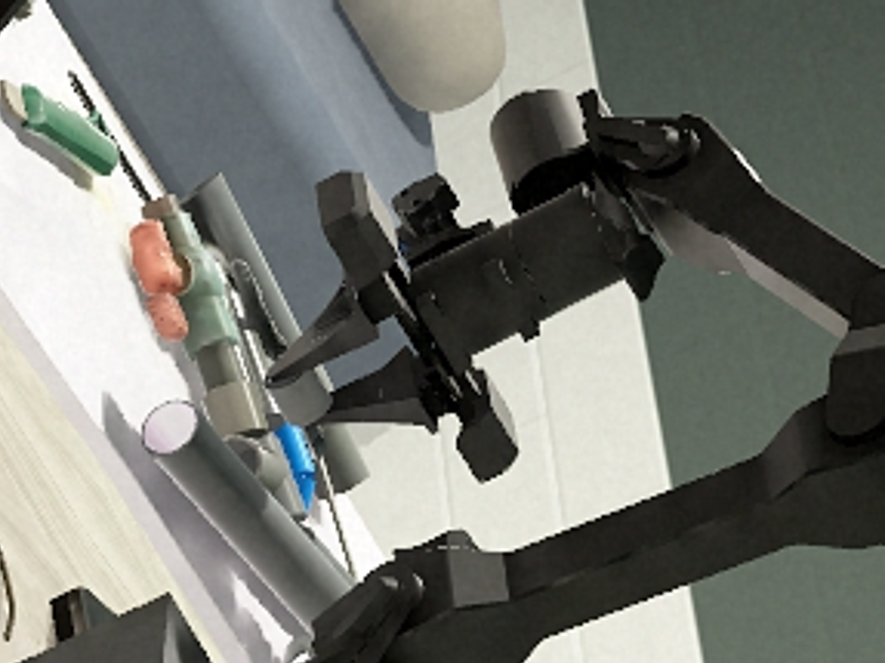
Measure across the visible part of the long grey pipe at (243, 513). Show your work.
Actual size ≈ 3.3 cm
Opposite edges: (222, 533), (267, 493)
Apparent size = sqrt((267 - 222)^2 + (533 - 493)^2) = 60 px
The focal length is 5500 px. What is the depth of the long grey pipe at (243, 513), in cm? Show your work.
Distance from the camera = focal length * actual size / apparent size = 5500 * 3.3 / 60 = 302.5 cm
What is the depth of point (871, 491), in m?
2.772
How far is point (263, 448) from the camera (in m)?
3.115
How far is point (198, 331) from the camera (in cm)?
315.7
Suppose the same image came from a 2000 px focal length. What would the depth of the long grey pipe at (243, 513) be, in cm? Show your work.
Distance from the camera = focal length * actual size / apparent size = 2000 * 3.3 / 60 = 110.0 cm
